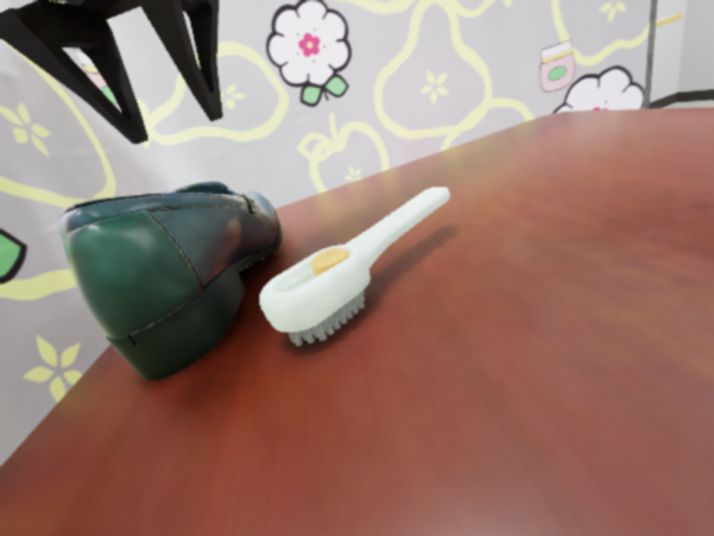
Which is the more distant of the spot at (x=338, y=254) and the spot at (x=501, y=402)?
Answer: The spot at (x=338, y=254)
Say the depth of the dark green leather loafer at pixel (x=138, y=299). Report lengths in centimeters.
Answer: ~18.5 centimetres
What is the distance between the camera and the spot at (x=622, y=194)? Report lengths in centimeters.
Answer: ~22.7 centimetres
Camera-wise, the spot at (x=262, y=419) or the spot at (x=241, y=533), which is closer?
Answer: The spot at (x=241, y=533)
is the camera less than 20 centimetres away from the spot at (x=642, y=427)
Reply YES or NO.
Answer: YES
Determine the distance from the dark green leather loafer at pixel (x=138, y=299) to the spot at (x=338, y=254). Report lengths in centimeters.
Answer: ~11.6 centimetres
